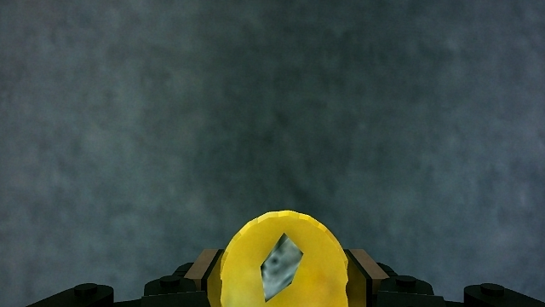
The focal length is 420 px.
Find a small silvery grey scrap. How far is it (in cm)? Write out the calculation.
Pixel: (277, 276)
Edge pixels: (264, 292), (295, 245)
Span in the image = sqrt((295 - 264)^2 + (292 - 245)^2) = 56 px
Real span ≈ 2.1 cm
Depth = focal length * real span / span in the image = 420 * 2.1 / 56 = 15.8 cm
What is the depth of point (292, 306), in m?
0.154
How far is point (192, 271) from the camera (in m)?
0.116
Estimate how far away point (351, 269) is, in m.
0.129
